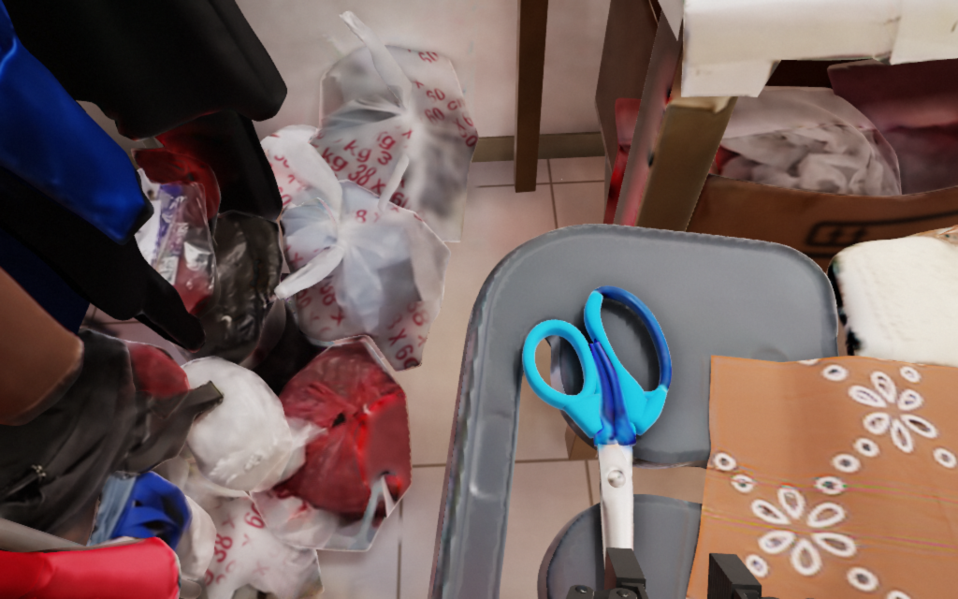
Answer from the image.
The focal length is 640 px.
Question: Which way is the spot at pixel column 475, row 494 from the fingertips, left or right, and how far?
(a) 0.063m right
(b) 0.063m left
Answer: b

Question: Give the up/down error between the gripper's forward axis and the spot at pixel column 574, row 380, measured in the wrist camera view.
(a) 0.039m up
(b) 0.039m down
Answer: a

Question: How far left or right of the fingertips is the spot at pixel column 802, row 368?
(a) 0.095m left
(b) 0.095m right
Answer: b

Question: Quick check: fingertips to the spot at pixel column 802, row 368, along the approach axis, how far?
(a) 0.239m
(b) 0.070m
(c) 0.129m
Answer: c

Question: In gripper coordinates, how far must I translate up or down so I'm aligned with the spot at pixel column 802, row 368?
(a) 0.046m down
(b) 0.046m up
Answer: b

